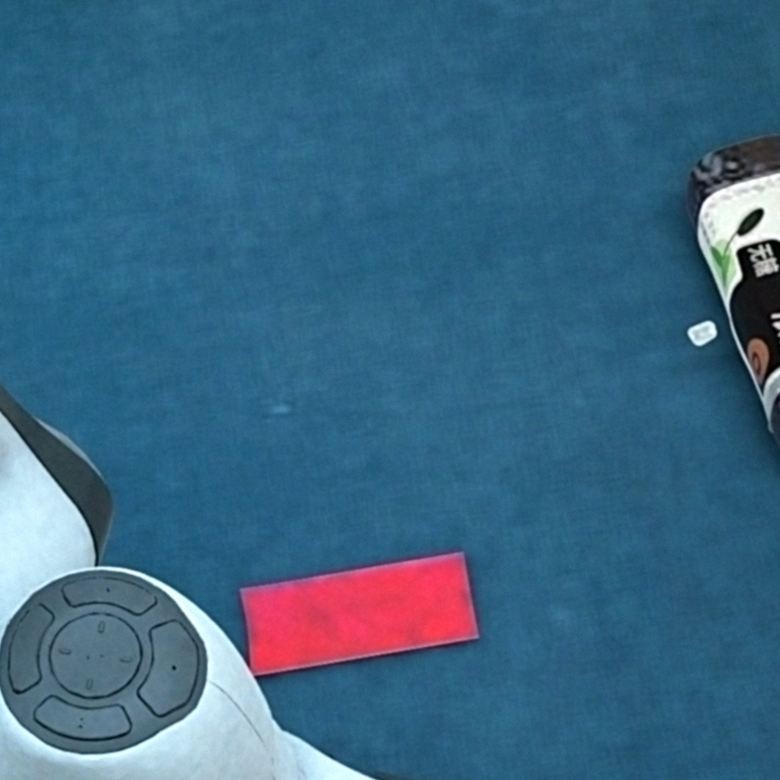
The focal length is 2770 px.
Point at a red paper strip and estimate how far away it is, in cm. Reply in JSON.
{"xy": [364, 617], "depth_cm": 133.4}
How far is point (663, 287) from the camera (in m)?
1.405
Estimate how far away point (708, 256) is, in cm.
138.7
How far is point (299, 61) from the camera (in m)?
1.484
